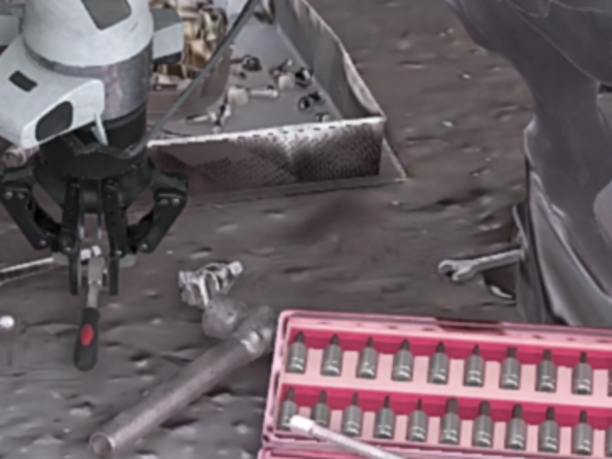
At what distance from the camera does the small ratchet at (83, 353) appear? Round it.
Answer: Roughly 210 cm
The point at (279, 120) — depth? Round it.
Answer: Roughly 249 cm
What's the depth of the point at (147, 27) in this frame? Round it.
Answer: Roughly 203 cm
